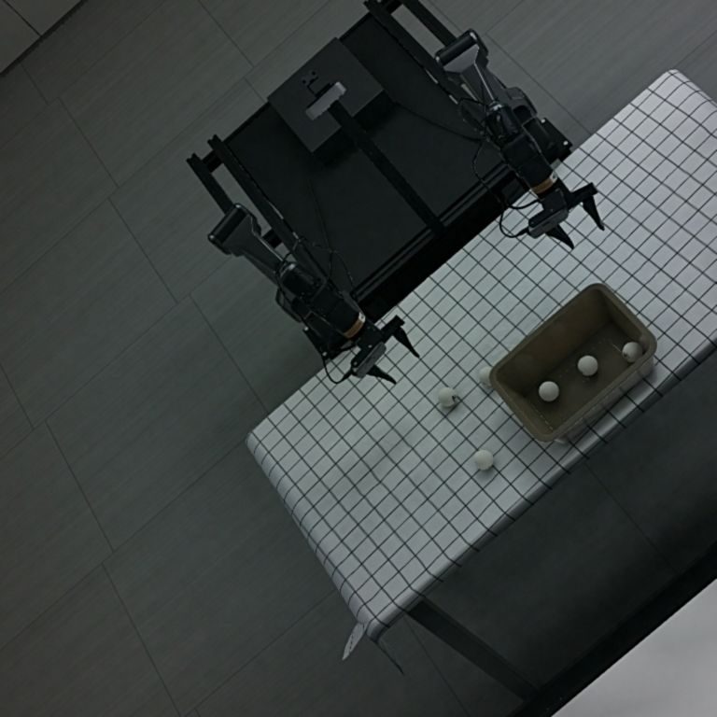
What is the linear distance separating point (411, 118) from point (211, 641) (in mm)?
1515

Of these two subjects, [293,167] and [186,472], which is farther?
[186,472]

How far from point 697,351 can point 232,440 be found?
182.3 centimetres

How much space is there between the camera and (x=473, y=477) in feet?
11.036

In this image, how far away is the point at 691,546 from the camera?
3.893 m

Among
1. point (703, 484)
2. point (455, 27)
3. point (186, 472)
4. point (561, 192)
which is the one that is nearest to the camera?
point (561, 192)

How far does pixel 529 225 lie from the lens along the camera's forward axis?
125.71 inches

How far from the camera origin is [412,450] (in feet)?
11.383

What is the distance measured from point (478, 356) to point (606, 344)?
0.289 meters

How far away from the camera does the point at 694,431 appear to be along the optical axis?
4030 mm

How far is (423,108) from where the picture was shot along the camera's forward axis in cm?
393.8

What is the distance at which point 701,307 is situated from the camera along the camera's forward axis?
3.288 m

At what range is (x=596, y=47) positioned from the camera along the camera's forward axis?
4759mm

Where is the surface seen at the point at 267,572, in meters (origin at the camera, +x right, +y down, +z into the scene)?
(-0.245, 0.577, 4.460)

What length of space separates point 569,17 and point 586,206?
1793mm

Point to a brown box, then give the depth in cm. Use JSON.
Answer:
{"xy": [566, 341], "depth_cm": 337.0}

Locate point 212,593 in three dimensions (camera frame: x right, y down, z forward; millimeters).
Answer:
(-398, 640, 4518)

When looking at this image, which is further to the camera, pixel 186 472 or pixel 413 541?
pixel 186 472
